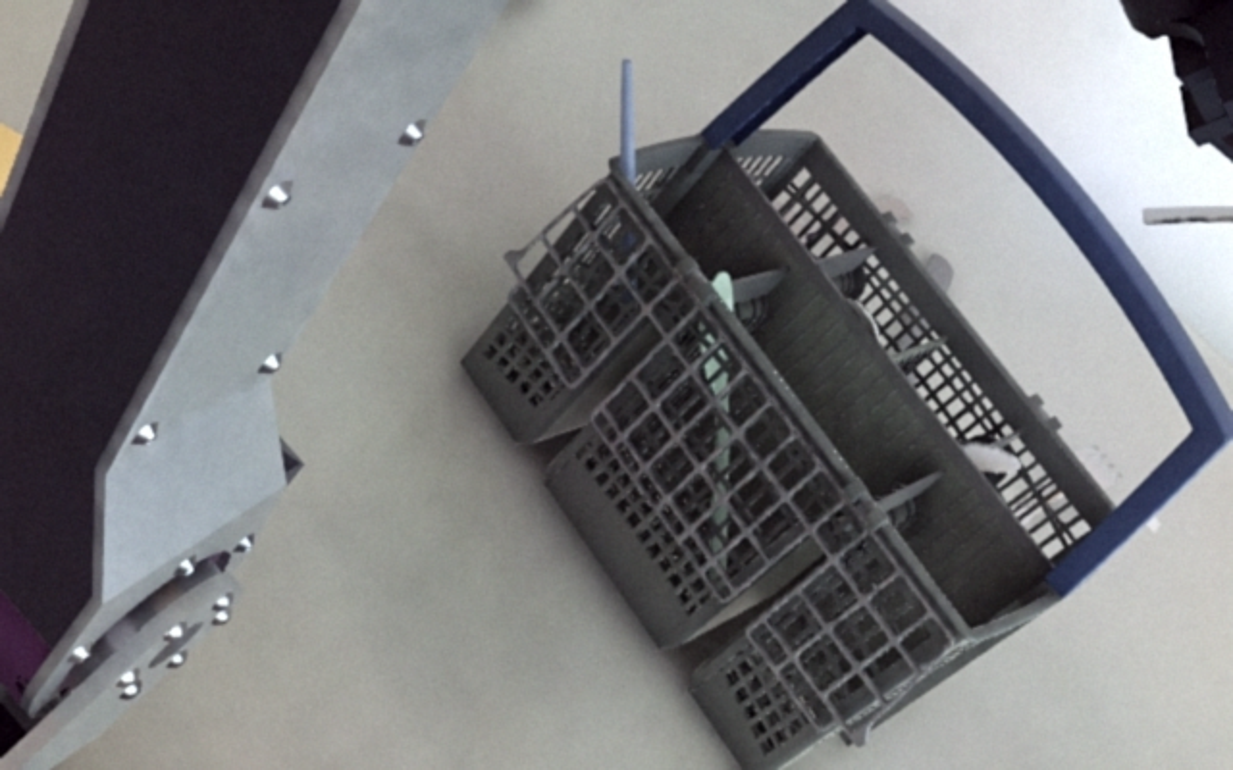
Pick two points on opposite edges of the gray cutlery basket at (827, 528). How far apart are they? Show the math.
Physical span ≈ 23.0 cm
Edges: (591, 553), (1094, 202)
Apparent span = √((1094 − 591)² + (553 − 202)²) = 613 px
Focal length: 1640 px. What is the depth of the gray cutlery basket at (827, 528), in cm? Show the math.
Distance = focal length × physical span ÷ apparent span = 1640 × 23.0 ÷ 613 = 61.5 cm
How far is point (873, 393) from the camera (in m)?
0.634
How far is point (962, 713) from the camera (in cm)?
72.3
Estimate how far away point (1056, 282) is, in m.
1.067
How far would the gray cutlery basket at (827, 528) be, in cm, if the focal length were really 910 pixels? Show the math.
Distance = focal length × physical span ÷ apparent span = 910 × 23.0 ÷ 613 = 34.1 cm
